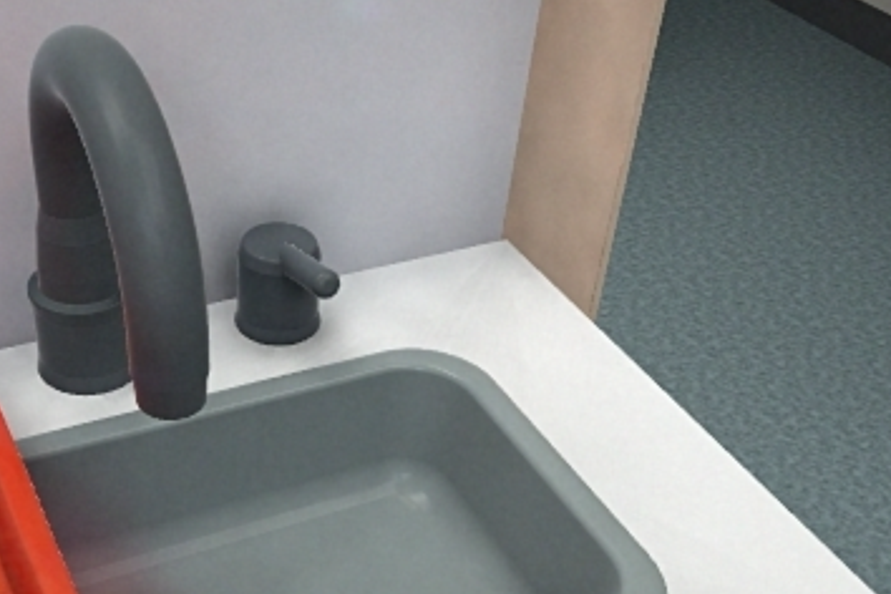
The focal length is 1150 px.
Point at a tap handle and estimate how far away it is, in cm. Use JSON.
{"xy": [265, 252], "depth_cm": 47.9}
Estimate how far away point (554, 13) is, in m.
0.500
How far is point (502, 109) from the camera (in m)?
0.535
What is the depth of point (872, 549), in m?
1.495
